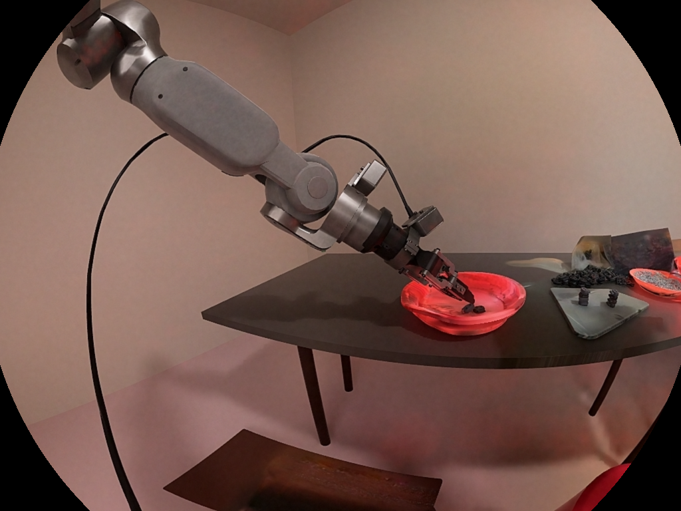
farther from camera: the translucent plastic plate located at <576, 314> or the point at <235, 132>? The translucent plastic plate located at <576, 314>
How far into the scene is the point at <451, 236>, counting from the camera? 1.4 m
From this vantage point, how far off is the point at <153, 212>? 1.1 m
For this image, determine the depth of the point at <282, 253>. 1.9 m
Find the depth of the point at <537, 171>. 1.0 m
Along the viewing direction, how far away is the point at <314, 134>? 1.8 m
